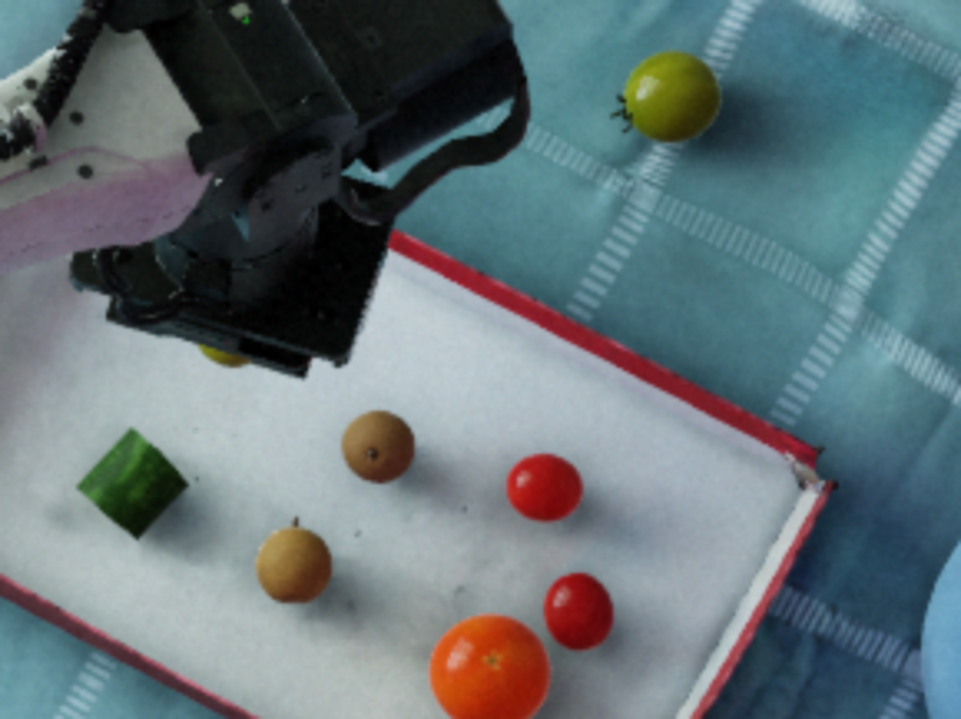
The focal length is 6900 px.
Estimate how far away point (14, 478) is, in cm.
254.8
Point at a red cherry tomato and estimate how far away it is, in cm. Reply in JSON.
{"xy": [581, 601], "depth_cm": 251.6}
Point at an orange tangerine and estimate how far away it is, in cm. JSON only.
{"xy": [502, 661], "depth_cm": 249.5}
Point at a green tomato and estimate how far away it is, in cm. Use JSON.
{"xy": [677, 77], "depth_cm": 256.8}
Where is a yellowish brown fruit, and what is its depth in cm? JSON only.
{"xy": [283, 571], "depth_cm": 251.1}
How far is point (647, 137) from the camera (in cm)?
257.9
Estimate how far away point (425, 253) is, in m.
2.546
